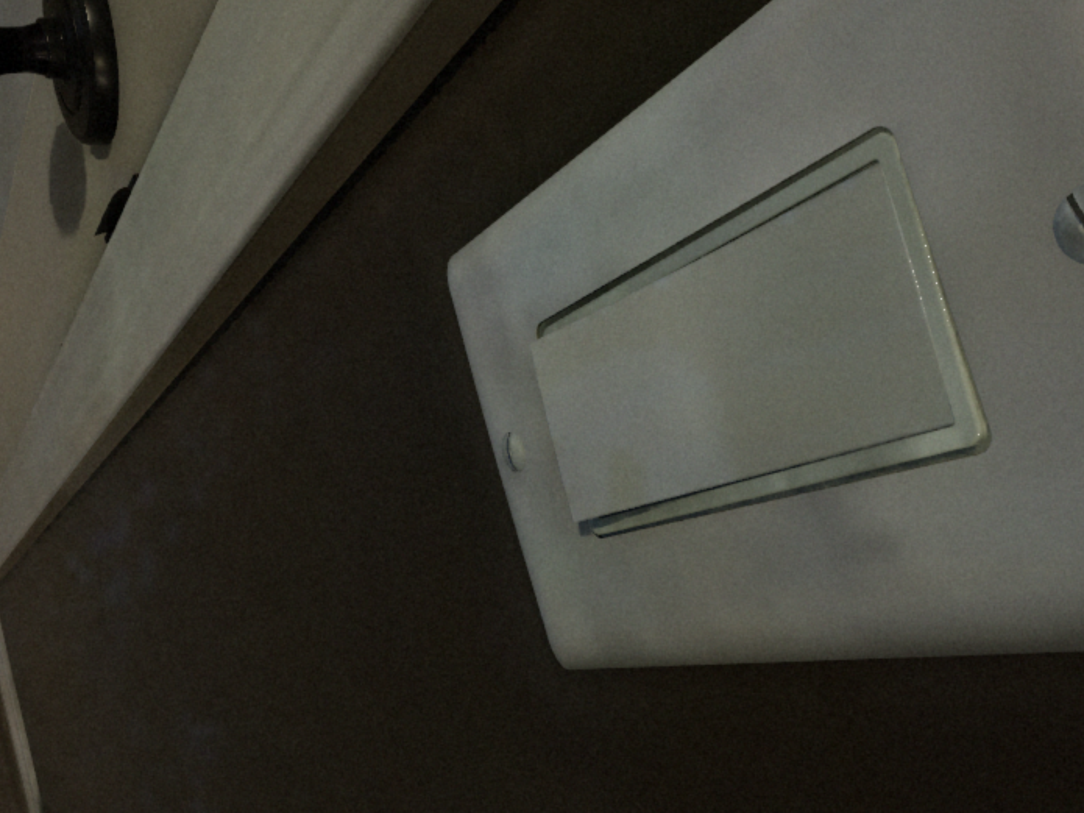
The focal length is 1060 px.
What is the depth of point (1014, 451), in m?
0.10
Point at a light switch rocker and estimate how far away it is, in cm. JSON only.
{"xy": [682, 401], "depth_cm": 13.4}
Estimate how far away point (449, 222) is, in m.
0.19
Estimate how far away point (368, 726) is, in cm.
26.9
